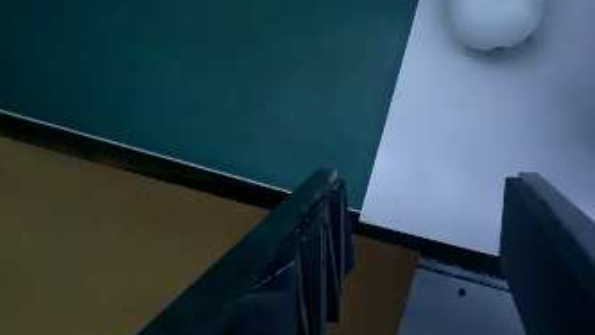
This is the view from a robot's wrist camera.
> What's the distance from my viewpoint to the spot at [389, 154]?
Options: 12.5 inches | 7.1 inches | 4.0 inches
7.1 inches
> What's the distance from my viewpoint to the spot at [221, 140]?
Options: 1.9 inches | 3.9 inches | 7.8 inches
7.8 inches
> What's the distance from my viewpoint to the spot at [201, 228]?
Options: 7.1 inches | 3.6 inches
7.1 inches
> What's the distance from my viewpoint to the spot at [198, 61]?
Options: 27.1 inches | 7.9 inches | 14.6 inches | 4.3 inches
7.9 inches
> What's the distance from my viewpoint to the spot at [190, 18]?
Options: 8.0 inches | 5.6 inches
8.0 inches
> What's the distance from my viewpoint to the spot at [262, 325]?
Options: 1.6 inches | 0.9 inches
1.6 inches
